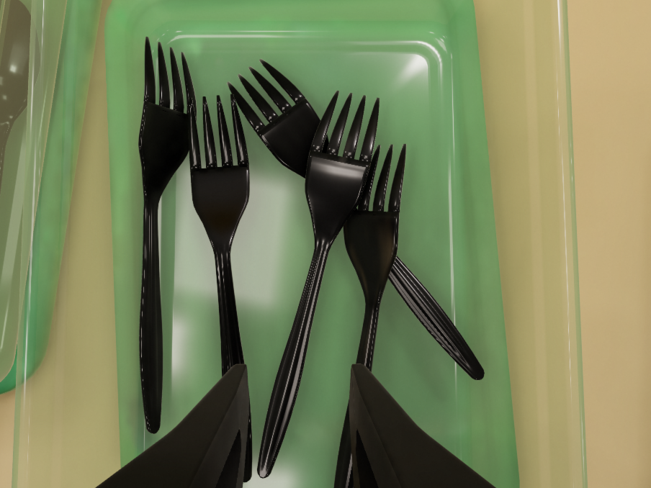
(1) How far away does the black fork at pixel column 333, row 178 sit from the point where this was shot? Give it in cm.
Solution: 17.8 centimetres
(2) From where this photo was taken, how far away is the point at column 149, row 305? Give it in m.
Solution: 0.179 metres
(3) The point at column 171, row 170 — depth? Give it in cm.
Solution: 18.6 centimetres
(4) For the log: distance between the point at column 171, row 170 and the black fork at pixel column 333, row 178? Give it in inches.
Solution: 2.5 inches
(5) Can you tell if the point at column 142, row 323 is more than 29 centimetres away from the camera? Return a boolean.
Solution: false
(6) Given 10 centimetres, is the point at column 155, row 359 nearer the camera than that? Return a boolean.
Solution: false
